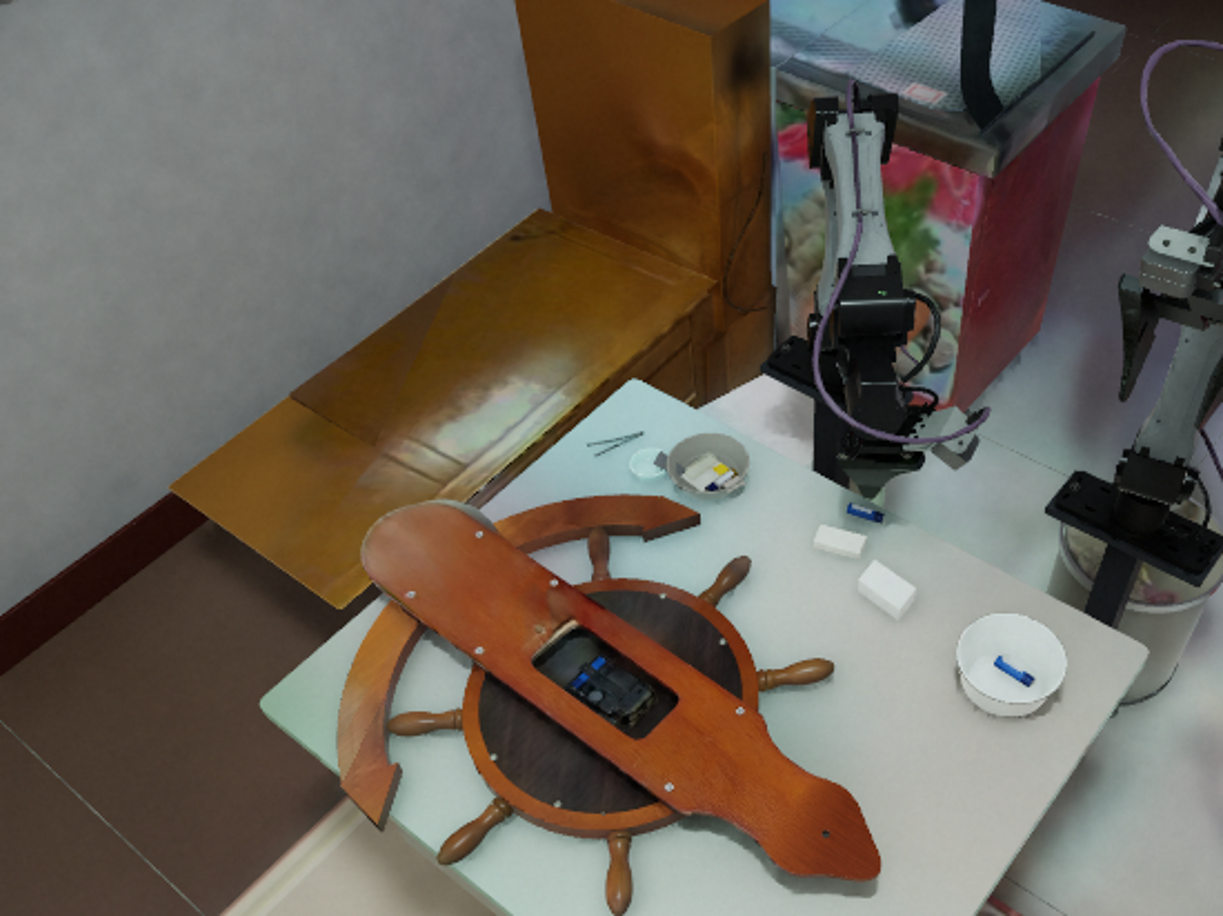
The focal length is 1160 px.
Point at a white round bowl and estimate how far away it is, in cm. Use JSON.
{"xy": [1006, 628], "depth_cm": 133.7}
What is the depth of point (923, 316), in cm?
209.2
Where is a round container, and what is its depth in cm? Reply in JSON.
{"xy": [739, 456], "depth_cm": 155.0}
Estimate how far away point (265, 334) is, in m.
2.21
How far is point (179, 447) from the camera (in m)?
2.18
